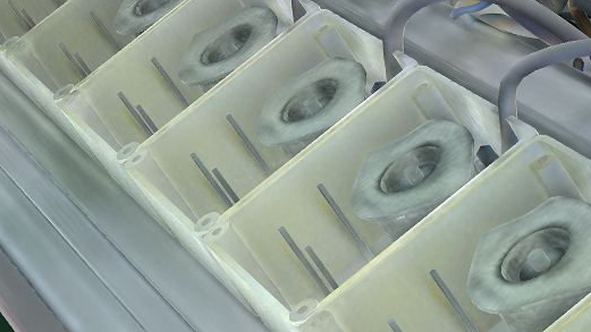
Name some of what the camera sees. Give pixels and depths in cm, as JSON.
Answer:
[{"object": "cream housing", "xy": [386, 159], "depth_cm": 42.4}]

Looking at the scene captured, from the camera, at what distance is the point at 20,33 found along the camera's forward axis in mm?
611

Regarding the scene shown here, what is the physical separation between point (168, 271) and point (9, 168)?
12.6 centimetres

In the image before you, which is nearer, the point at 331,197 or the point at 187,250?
the point at 331,197

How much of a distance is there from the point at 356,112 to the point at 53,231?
0.362 ft

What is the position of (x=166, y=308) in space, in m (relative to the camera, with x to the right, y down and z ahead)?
(-0.027, 0.029, 0.484)

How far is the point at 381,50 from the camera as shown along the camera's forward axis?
44.9 centimetres

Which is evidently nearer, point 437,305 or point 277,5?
point 437,305

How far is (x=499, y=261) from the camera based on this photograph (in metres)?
0.38

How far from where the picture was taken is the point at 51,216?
551mm

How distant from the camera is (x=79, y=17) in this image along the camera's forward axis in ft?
1.85

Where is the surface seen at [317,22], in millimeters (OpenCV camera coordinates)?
(4, -29, 477)

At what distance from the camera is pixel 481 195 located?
387 mm

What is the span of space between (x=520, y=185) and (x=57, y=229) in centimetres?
18.1

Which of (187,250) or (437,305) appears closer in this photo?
(437,305)

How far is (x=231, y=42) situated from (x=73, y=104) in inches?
1.50

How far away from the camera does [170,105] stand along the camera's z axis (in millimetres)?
525

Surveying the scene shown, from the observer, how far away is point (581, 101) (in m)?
0.43
